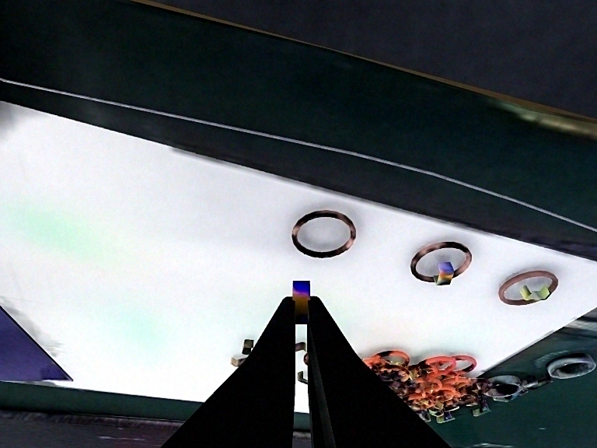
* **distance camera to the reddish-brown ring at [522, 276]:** 0.143 metres
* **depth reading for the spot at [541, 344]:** 0.193 metres
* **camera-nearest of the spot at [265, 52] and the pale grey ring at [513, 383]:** the spot at [265, 52]
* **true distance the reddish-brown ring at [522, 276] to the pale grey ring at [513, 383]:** 0.117 metres
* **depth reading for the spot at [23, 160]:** 0.105 metres
